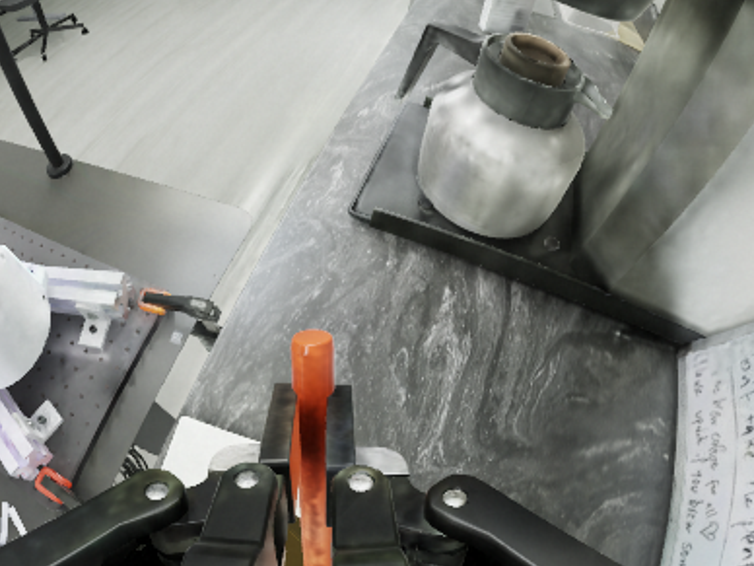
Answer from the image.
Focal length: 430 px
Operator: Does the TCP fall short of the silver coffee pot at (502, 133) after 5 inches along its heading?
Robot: yes
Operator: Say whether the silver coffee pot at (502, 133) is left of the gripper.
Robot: no
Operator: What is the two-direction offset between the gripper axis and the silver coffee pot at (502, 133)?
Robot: right: 5.8 inches, up: 3.7 inches
